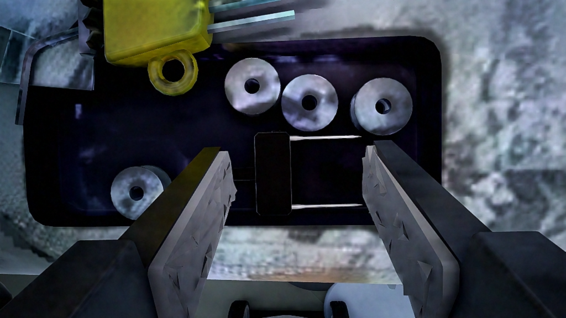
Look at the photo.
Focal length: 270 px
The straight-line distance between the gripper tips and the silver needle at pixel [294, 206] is 4cm.
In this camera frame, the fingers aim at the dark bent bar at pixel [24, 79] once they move up.
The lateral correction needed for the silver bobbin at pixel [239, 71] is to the left.
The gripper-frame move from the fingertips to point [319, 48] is 1cm right, 3cm up and 5cm forward.
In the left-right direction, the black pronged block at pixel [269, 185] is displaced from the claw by 1cm left.
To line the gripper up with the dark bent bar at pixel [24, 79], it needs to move 10cm left.
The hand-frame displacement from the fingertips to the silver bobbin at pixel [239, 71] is 2cm left, 2cm up and 5cm forward.
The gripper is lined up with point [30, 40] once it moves 10cm left and 3cm up.
